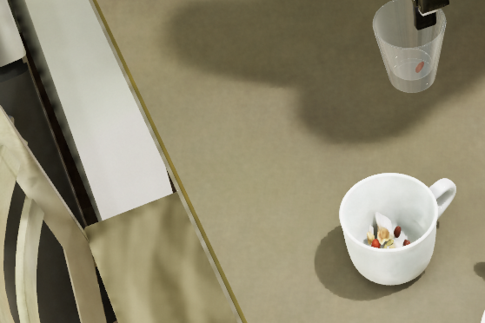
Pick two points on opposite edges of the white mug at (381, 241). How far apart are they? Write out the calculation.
Physical span ≈ 10.4 cm
Edge pixels: (367, 278), (407, 175)
Apparent span = √((407 − 367)² + (278 − 175)²) = 110 px
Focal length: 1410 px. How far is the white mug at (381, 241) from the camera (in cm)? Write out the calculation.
Depth = focal length × physical span ÷ apparent span = 1410 × 10.4 ÷ 110 = 133.3 cm
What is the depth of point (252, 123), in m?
1.487
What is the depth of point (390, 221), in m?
1.369
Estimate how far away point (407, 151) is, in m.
1.445
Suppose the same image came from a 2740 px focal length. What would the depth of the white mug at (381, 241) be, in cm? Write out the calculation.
Depth = focal length × physical span ÷ apparent span = 2740 × 10.4 ÷ 110 = 259.1 cm
